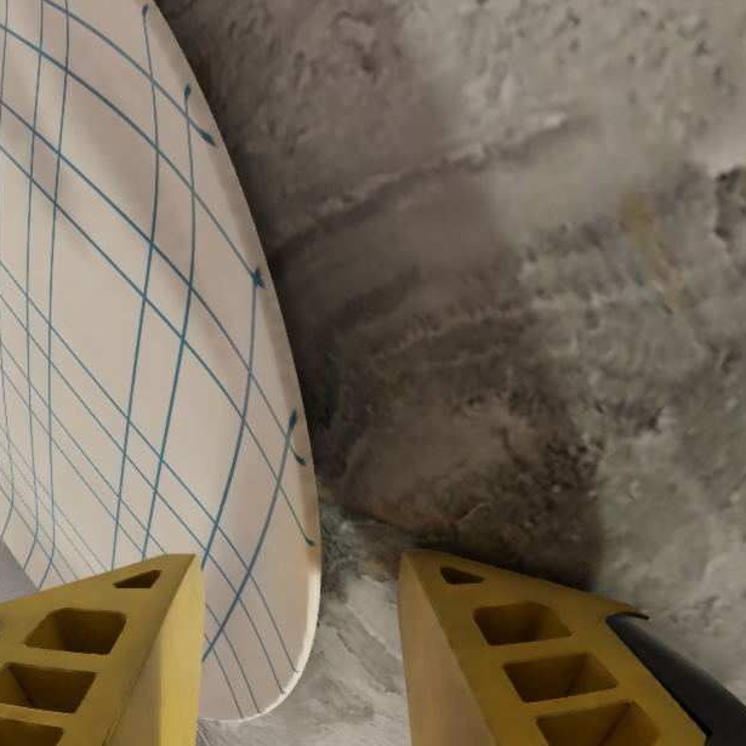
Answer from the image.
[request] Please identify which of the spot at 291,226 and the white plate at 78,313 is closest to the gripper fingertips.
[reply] The spot at 291,226.
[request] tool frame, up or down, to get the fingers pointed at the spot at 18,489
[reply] Down.
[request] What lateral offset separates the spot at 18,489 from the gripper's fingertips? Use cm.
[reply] 11.2 cm left.
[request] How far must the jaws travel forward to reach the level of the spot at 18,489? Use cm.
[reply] 10.9 cm.
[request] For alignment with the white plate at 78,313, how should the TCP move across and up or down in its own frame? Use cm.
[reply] 4.9 cm left, then 2.4 cm up.
